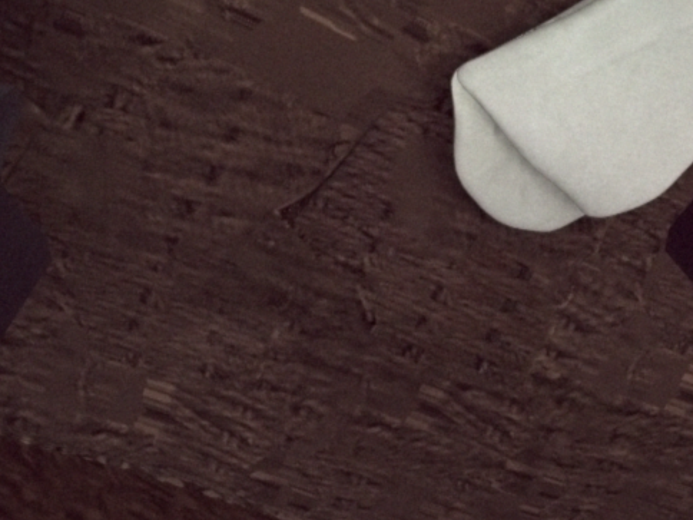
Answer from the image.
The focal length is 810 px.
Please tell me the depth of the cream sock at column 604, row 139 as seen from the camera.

8.9 inches.

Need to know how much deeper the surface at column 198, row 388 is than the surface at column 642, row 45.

1.4 inches.

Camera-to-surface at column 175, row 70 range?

8.7 inches.

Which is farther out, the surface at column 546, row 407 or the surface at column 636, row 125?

The surface at column 546, row 407.

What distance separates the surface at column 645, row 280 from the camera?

10.4 inches.

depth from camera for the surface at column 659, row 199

10.0 inches.

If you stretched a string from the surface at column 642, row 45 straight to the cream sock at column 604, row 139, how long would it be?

1.0 inches.

